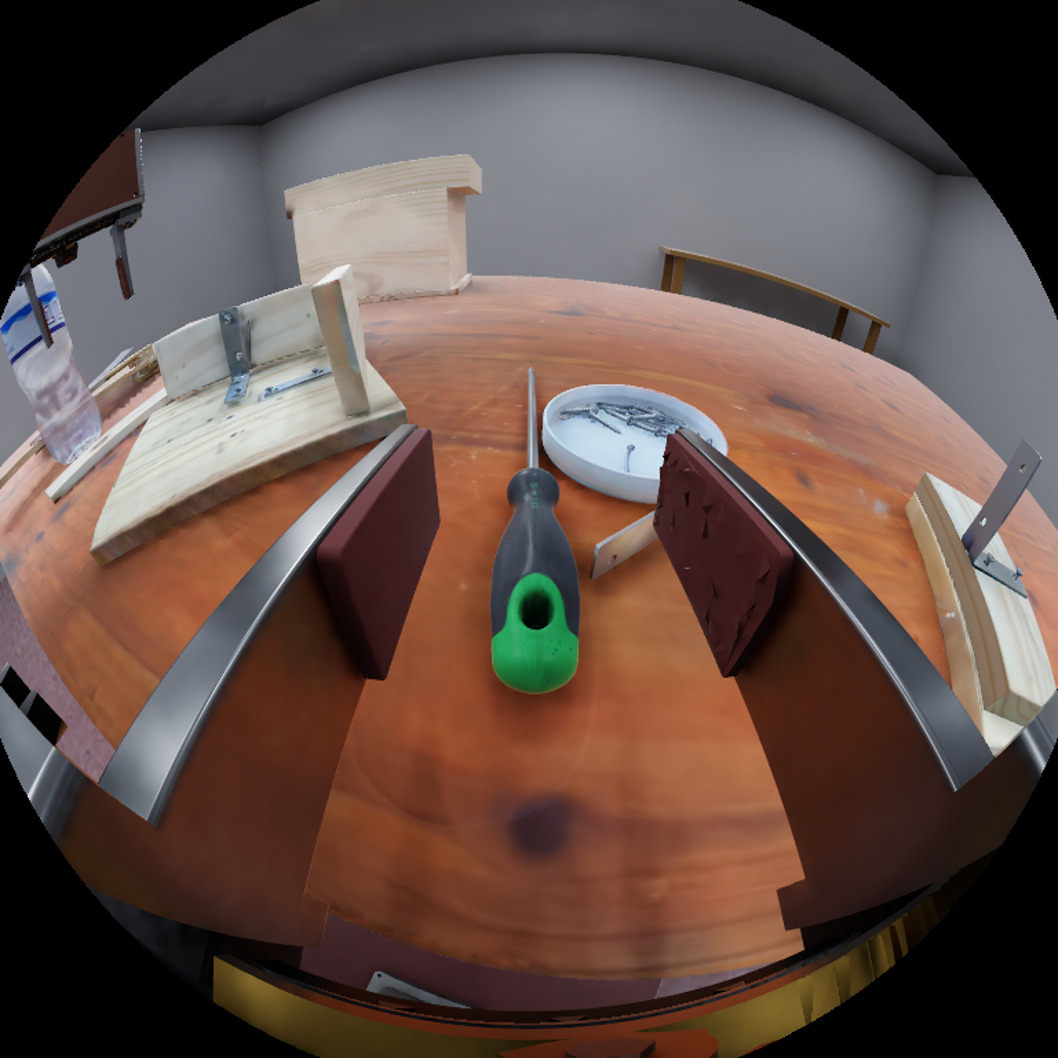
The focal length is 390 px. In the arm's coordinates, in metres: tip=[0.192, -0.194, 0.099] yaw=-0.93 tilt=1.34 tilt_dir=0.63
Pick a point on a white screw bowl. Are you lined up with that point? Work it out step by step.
White screw bowl: at (598, 458)
Where the gripper would land if it went straight down: (540, 578)
Error right in the picture ≈ 0.031 m
Error up in the picture ≈ 0.093 m
Picture right, in the arm's axes = (cos(yaw), sin(yaw)) = (cos(-0.93), sin(-0.93)) = (0.598, -0.802)
Picture up, in the arm's axes = (-sin(yaw), cos(yaw)) = (0.802, 0.598)
Move = error right · picture right + error up · picture up = 0.031 · (0.598, -0.802) + 0.093 · (0.802, 0.598) = (0.093, 0.031) m
Goal = tip + move = (0.192, -0.194) + (0.093, 0.031) = (0.285, -0.163) m
Length of the move = √(0.093² + 0.031²) = 0.098 m
Lined up (within 0.02 m)? 0.098 ≥ 0.02, so no
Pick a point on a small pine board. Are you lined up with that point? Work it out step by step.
Small pine board: at (944, 513)
Where the gripper would land if it went straight down: (540, 578)
Error right in the picture ≈ 0.223 m
Error up in the picture ≈ 0.033 m
Picture right, in the arm's axes = (cos(yaw), sin(yaw)) = (cos(-0.93), sin(-0.93)) = (0.598, -0.802)
Picture up, in the arm's axes = (-sin(yaw), cos(yaw)) = (0.802, 0.598)
Move = error right · picture right + error up · picture up = 0.223 · (0.598, -0.802) + 0.033 · (0.802, 0.598) = (0.160, -0.159) m
Goal = tip + move = (0.192, -0.194) + (0.160, -0.159) = (0.352, -0.353) m
Length of the move = √(0.160² + (-0.159)²) = 0.226 m
Lined up (within 0.02 m)? 0.226 ≥ 0.02, so no
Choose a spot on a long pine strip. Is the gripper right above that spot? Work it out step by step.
Long pine strip: at (101, 448)
Where the gripper would land if it went straight down: (540, 578)
Error right in the picture ≈ -0.413 m
Error up in the picture ≈ 0.139 m
Picture right, in the arm's axes = (cos(yaw), sin(yaw)) = (cos(-0.93), sin(-0.93)) = (0.598, -0.802)
Picture up, in the arm's axes = (-sin(yaw), cos(yaw)) = (0.802, 0.598)
Move = error right · picture right + error up · picture up = -0.413 · (0.598, -0.802) + 0.139 · (0.802, 0.598) = (-0.135, 0.414) m
Goal = tip + move = (0.192, -0.194) + (-0.135, 0.414) = (0.057, 0.220) m
Length of the move = √((-0.135)² + 0.414²) = 0.435 m
Lined up (within 0.02 m)? 0.435 ≥ 0.02, so no
